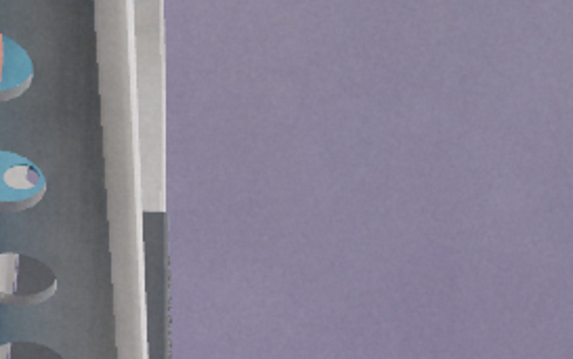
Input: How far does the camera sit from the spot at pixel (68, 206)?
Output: 146mm
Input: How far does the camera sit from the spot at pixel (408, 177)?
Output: 661mm
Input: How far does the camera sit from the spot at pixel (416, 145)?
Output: 650mm
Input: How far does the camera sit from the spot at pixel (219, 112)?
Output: 633mm
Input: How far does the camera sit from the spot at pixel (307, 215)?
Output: 672mm
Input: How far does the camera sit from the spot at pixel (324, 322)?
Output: 717mm
